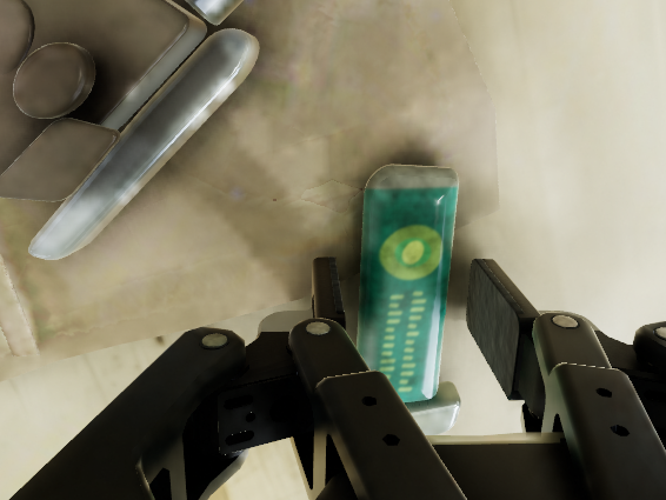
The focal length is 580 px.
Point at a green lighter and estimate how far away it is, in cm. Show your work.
Location: (425, 233)
Edge pixels: (358, 300), (446, 299)
Size in pixels = sqrt((446 - 358)^2 + (300 - 299)^2) = 88 px
Physical size: about 2.4 cm
Depth = focal length * physical size / size in pixels = 580 * 2.4 / 88 = 15.8 cm
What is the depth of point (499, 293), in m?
0.142
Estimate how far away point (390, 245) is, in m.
0.149
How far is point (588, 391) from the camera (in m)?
0.092
